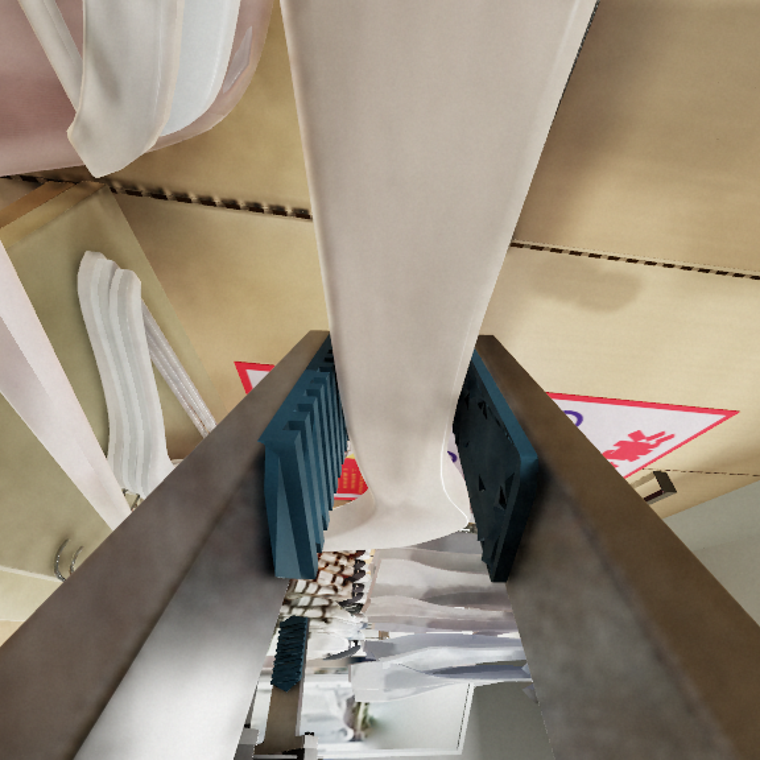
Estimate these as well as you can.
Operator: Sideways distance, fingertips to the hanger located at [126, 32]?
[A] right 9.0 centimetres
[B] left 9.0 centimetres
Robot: B
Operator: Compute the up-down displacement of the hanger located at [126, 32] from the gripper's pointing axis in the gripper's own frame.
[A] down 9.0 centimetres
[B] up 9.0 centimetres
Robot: B
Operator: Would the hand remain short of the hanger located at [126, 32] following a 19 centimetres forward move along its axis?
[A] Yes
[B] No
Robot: B
